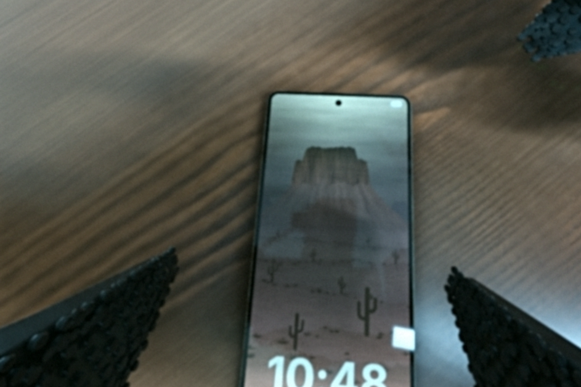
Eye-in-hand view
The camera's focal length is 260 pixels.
How close are the fingertips to the point at (x=559, y=171), distance-wise? Use a full sentence.
=> Measured from the fingertips, the point at (x=559, y=171) is 14.1 centimetres away.
